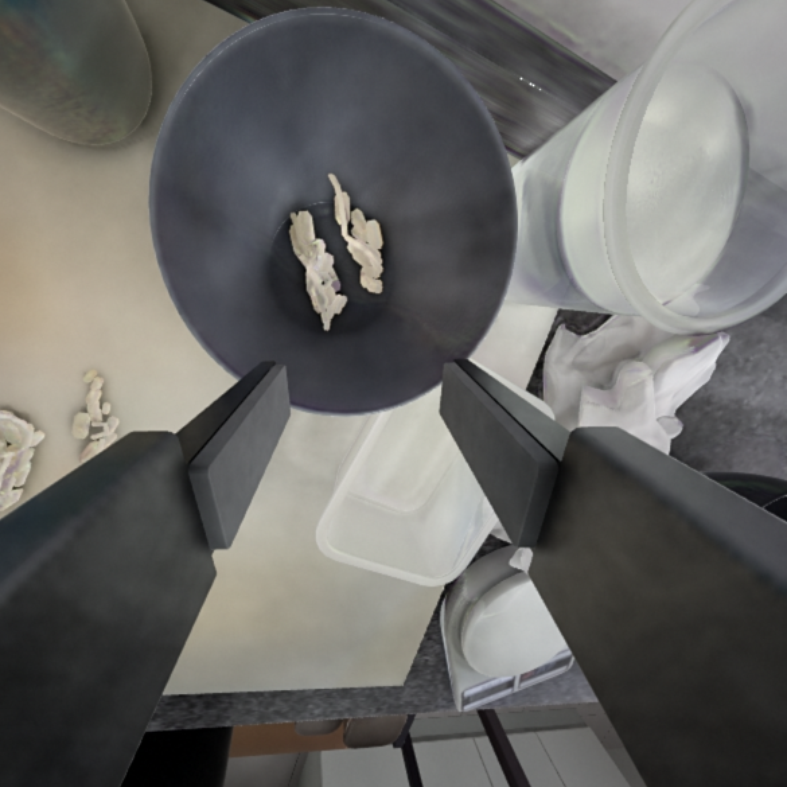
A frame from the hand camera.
[request] In this picture, the grey bowl seen at (335, 119) is left of the gripper or right?
(A) right
(B) left
[reply] B
[request] In this picture, the spot at pixel (258, 600) is left of the gripper or right?
(A) right
(B) left
[reply] B
[request] In this picture, the shredded food seen at (310, 244) is left of the gripper or right?
(A) right
(B) left
[reply] B
[request] In this picture, the spot at pixel (427, 347) is left of the gripper or right?
(A) left
(B) right
[reply] B
[request] In the direction the gripper is pointing, how far off is the spot at pixel (258, 600)?
(A) 11.3 cm
(B) 3.7 cm
(C) 7.8 cm
(D) 5.4 cm
[reply] C
